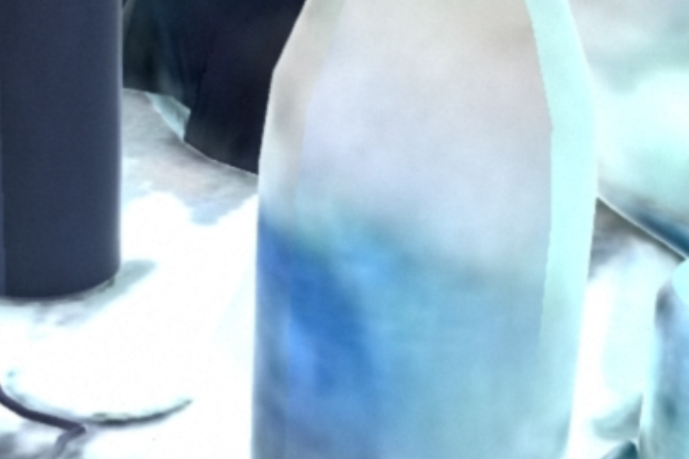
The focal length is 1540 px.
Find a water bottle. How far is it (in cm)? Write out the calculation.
Pixel: (448, 240)
Edges: (253, 328), (580, 339)
Apparent span = √((580 − 253)² + (339 − 328)²) = 327 px
True span ≈ 6.6 cm
Depth = focal length × true span / apparent span = 1540 × 6.6 / 327 = 31.1 cm
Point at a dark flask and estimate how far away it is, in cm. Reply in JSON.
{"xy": [22, 24], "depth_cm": 52.0}
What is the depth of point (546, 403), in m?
0.309
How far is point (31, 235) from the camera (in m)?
0.547
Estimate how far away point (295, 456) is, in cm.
31.7
